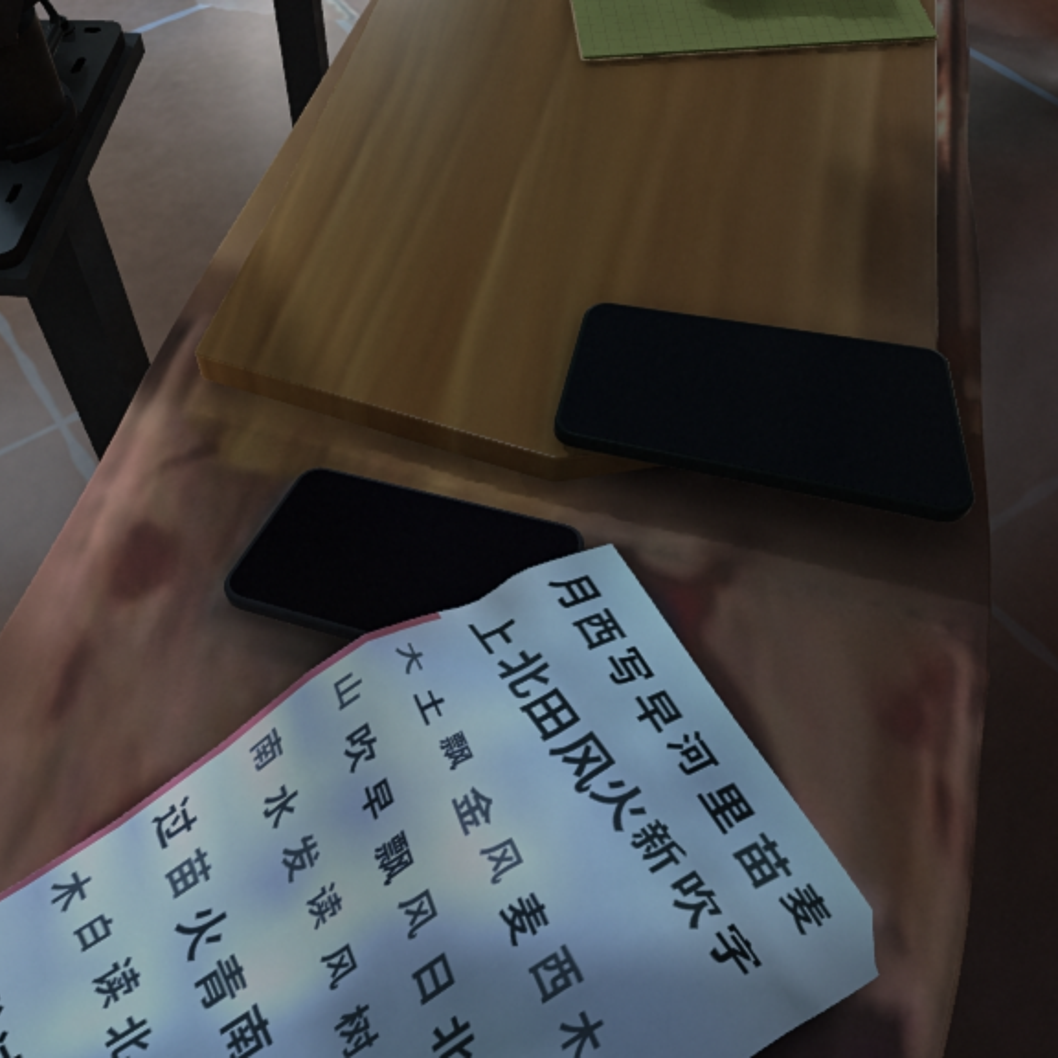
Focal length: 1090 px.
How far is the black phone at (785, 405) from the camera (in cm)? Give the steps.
Actual size ≈ 16.0 cm
Endpoints: (569, 362), (964, 441)
Size in pixels = √((964 - 569)² + (441 - 362)²) = 403 px
Depth = focal length · actual size / size in pixels = 1090 · 16.0 / 403 = 43.3 cm
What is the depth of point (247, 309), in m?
0.52
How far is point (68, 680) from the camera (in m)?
0.43
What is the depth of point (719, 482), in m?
0.47
